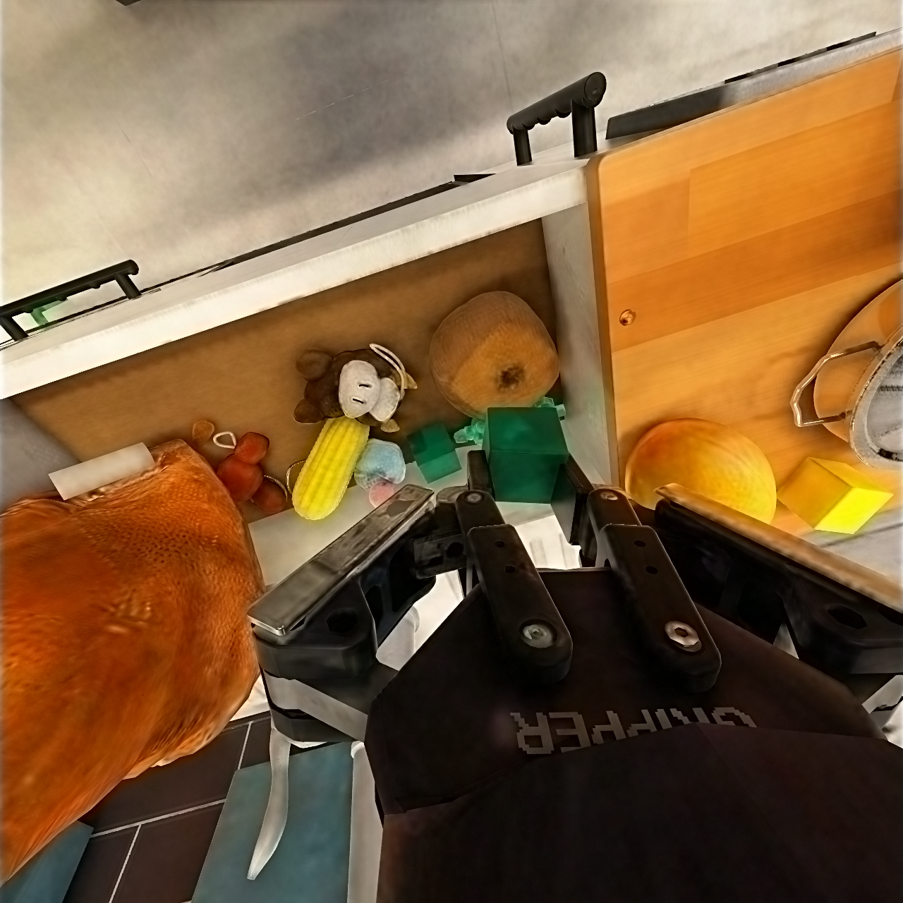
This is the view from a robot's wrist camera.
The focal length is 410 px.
Along the line the hand is pointing, how far ahead of the fingertips does the small yellow cube lie?
Answer:
Approx. 3.3 cm.
How much distance separates the camera from the light blue plush near <385, 459>?
Answer:
Estimated at 27.9 cm.
Is the gripper more to the left than the yellow toy corn cob is? (Y/N)
Answer:
N
Identify whether the light blue plush near <385, 459> is left or right of the gripper in the image.
Answer:
Left!
How far to the side of the end effector does the small yellow cube lie?
Answer:
17.8 cm right or so.
If the hand keeps moving straight where it points, how far until the fingertips are level with the yellow toy corn cob?
Answer:
9.5 cm.
